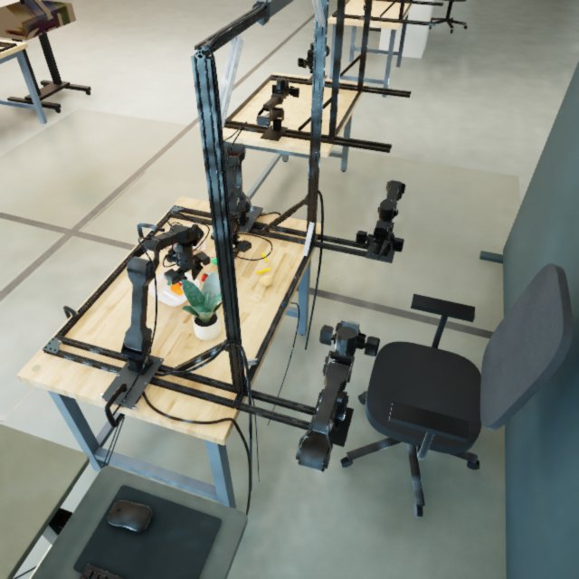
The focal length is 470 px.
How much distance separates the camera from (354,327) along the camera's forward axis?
143.1 cm

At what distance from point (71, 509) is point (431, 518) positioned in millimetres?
1565

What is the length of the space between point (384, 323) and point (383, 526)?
1196 millimetres

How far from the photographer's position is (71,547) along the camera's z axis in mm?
1176

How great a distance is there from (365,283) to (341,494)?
1.435m

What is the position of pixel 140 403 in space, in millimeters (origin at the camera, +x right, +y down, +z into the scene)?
(-495, 381, 1569)

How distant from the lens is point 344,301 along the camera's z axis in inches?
118.93

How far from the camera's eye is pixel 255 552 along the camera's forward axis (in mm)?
1943

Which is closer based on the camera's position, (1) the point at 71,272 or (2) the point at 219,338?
(2) the point at 219,338

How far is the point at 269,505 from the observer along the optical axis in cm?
208.2

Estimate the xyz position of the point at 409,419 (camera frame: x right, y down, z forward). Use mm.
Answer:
(410, 444, 1613)

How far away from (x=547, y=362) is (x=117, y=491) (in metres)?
1.277

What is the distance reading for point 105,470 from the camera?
1322 millimetres

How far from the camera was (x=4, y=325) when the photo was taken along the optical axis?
2853 mm

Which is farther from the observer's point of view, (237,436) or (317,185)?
(237,436)

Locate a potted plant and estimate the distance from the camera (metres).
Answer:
(210, 331), 1.745 metres

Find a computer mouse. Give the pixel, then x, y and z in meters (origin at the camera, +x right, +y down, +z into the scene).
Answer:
[118,515], at (-0.437, 0.575, 1.202)

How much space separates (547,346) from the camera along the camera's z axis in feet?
4.666

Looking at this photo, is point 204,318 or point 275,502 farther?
point 275,502
